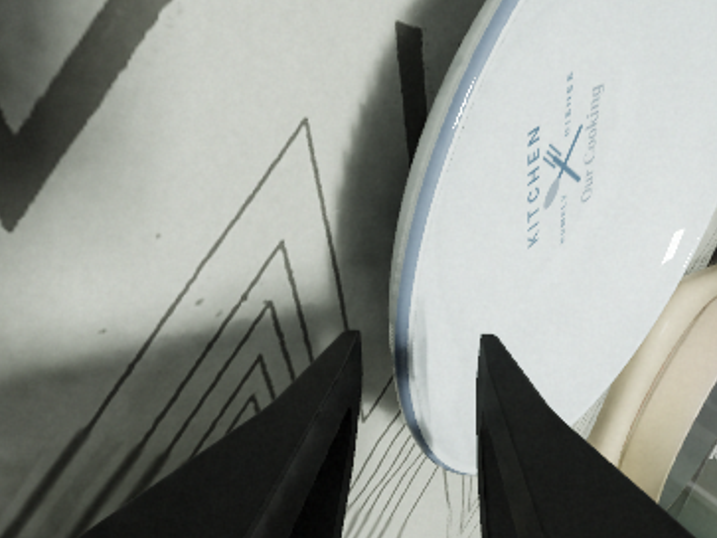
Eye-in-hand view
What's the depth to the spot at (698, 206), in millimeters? ~204 millimeters
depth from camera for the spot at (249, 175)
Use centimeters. ~10.9 centimeters
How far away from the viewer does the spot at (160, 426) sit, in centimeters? ~12.1 centimeters
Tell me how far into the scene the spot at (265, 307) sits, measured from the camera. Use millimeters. ~124 millimeters
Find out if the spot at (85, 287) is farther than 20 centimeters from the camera No
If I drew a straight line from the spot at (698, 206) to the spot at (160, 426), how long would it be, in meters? ~0.192 meters
